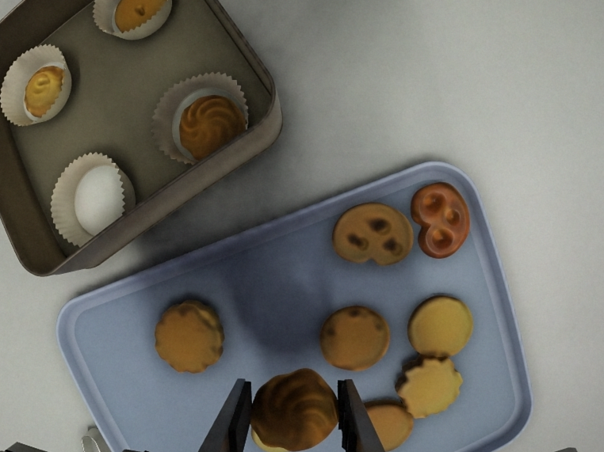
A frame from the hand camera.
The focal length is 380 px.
Laterally, the brown spotted round cookie at (x=345, y=339) lies away from the gripper tips by 3.0 centimeters right.
In the plane normal to the approach direction, the tool must move to align with the light brown pretzel cookie at (x=365, y=234) by 4.1 centimeters right and 7.8 centimeters up.
Relative to the jaws, the side-to-side position of the yellow scalloped cookie at (x=437, y=390) is 9.1 centimeters right.
Getting the TCP in line with the white paper cup at (x=106, y=17) takes 13.9 centimeters left and 23.4 centimeters up.
Seen from the gripper's frame, the fingertips reach the reddish-brown pretzel cookie at (x=444, y=241) by moving 9.2 centimeters right, 7.4 centimeters up and 5.5 centimeters forward.
Lining up the fingers on the scalloped round cookie at (x=202, y=339) means moving them 5.7 centimeters left and 1.4 centimeters up.
Along where the gripper points, the separation between its tips and the yellow scalloped cookie at (x=437, y=390) is 4.7 centimeters.
